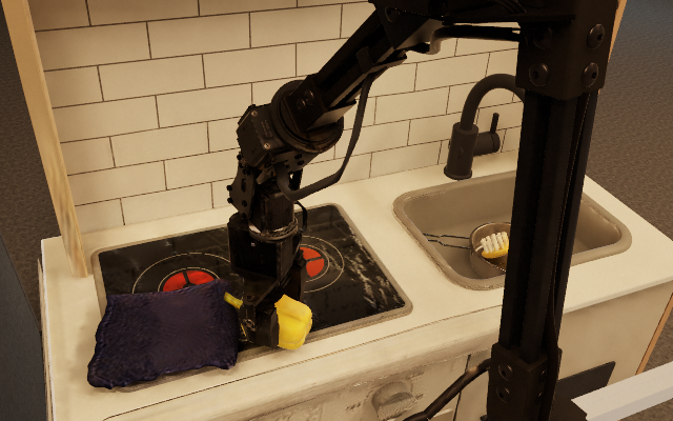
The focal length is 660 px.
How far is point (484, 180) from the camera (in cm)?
82.6
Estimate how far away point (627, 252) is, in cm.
72.7
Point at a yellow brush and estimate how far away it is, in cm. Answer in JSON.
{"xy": [502, 245], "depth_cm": 78.8}
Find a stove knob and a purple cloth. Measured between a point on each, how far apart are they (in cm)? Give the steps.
Stove knob: pixel (394, 399), depth: about 60.7 cm
Purple cloth: pixel (136, 334), depth: about 56.7 cm
Difference in the image plane: about 23.6 cm
Depth difference = 60.7 - 56.7 = 4.0 cm
Straight-line distance = sqrt(difference in the image plane^2 + depth difference^2) = sqrt(23.6^2 + 4.0^2) = 23.9 cm
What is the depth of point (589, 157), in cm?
227.4
